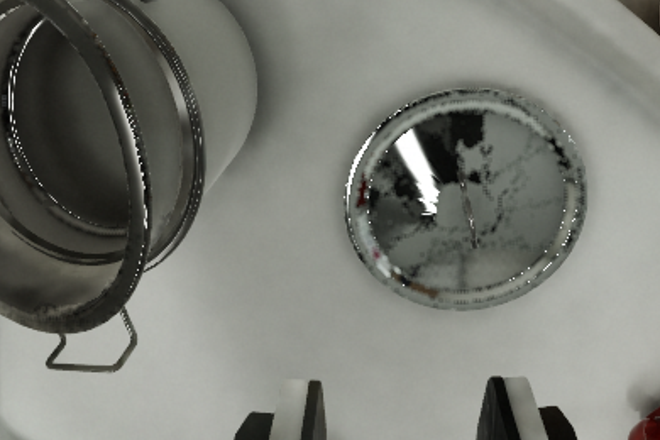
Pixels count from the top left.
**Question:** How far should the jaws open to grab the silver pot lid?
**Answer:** 10.0 cm

